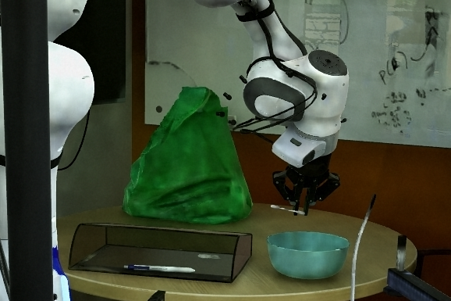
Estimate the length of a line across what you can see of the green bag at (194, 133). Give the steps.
Real span: about 34.9 cm
Opposite edges: (185, 221), (200, 86)
Apparent span = sqrt((200 - 185)^2 + (221 - 86)^2) = 136 px
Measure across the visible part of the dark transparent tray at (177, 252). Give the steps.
Real span: about 36.4 cm
Opposite edges: (71, 245), (249, 258)
Apparent span = sqrt((249 - 71)^2 + (258 - 245)^2) = 178 px
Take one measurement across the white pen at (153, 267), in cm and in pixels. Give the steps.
Real span: about 14.2 cm
Opposite edges: (124, 266), (194, 270)
Apparent span = sqrt((194 - 124)^2 + (270 - 266)^2) = 70 px
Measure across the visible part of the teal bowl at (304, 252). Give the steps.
Real span: about 15.5 cm
Opposite edges: (269, 255), (347, 255)
Apparent span = 347 - 269 = 78 px
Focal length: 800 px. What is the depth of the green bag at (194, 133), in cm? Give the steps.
Distance = focal length * real span / apparent span = 800 * 34.9 / 136 = 205.3 cm
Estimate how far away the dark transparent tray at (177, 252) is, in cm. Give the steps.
Distance = focal length * real span / apparent span = 800 * 36.4 / 178 = 163.6 cm
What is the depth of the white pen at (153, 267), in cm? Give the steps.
Distance = focal length * real span / apparent span = 800 * 14.2 / 70 = 162.3 cm
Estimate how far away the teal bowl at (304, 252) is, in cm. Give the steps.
Distance = focal length * real span / apparent span = 800 * 15.5 / 78 = 159.0 cm
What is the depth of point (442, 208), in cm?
236.1
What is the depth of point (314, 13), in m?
2.36
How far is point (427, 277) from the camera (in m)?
2.42
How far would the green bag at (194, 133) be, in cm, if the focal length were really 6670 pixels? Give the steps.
Distance = focal length * real span / apparent span = 6670 * 34.9 / 136 = 1711.6 cm
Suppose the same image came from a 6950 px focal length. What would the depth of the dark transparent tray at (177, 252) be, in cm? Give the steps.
Distance = focal length * real span / apparent span = 6950 * 36.4 / 178 = 1421.2 cm
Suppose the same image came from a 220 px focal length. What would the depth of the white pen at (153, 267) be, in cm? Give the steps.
Distance = focal length * real span / apparent span = 220 * 14.2 / 70 = 44.6 cm
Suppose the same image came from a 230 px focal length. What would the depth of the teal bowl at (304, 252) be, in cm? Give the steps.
Distance = focal length * real span / apparent span = 230 * 15.5 / 78 = 45.7 cm
